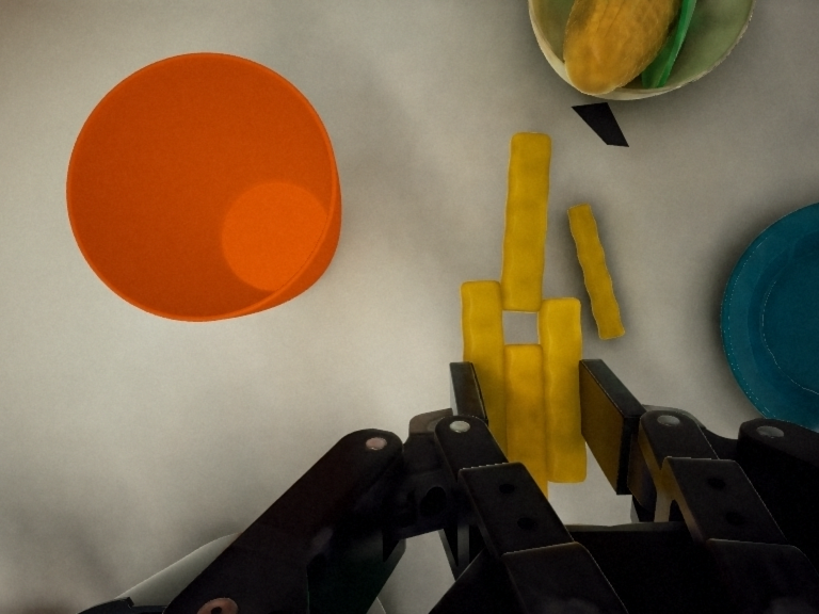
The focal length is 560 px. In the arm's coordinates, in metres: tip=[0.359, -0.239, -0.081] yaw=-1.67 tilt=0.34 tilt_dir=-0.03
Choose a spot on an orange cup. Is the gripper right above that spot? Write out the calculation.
Orange cup: pixel (171, 200)
Spot straight below the gripper: (520, 389)
Offset right in the image ≈ -0.120 m
Offset up in the image ≈ 0.069 m
Image right, in the arm's axes = (cos(yaw), sin(yaw)) = (cos(-1.67), sin(-1.67)) = (-0.099, -0.995)
Image up, in the arm's axes = (-sin(yaw), cos(yaw)) = (0.995, -0.099)
Move = offset right * image right + offset up * image up = -0.120 * (-0.099, -0.995) + 0.069 * (0.995, -0.099) = (0.081, 0.113) m
New position = tip + move = (0.359, -0.239) + (0.081, 0.113) = (0.440, -0.126) m
Distance to move = sqrt(0.081^2 + 0.113^2) = 0.139 m
Lined up (within 0.02 m)? 0.139 >= 0.02, so no
